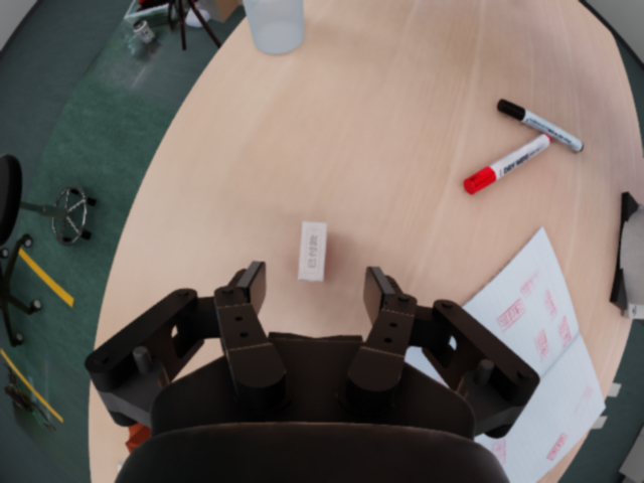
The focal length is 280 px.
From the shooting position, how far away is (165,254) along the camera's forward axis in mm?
220

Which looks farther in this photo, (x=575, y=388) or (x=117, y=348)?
(x=575, y=388)

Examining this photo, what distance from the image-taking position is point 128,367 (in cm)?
6.2

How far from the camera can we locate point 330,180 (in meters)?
0.228

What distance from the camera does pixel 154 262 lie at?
219 mm

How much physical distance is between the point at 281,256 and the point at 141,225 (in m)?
0.138

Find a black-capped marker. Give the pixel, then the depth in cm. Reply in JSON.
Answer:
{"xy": [550, 127], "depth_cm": 22.5}

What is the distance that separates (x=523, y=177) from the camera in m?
0.236

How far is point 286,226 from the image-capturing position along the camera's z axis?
0.225 meters

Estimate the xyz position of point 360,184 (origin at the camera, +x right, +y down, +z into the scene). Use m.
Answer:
(0.033, -0.048, 0.229)

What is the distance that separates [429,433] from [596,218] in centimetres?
41.2

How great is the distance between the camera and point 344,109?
0.765ft

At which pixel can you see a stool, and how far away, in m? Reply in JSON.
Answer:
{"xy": [15, 188], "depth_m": 0.469}

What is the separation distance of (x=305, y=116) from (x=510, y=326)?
0.281 meters

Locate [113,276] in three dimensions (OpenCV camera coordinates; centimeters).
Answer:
(-20.4, 3.4, 21.6)

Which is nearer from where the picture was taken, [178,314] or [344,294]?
[178,314]

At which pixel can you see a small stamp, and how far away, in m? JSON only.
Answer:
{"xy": [305, 272], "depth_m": 0.156}

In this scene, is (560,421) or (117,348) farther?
(560,421)

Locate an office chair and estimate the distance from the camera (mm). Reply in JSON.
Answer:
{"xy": [25, 240], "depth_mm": 862}

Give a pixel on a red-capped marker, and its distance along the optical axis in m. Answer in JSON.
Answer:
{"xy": [535, 148], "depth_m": 0.221}

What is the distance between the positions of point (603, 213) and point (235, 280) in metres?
0.446

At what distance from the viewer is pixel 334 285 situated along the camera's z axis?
22.3cm
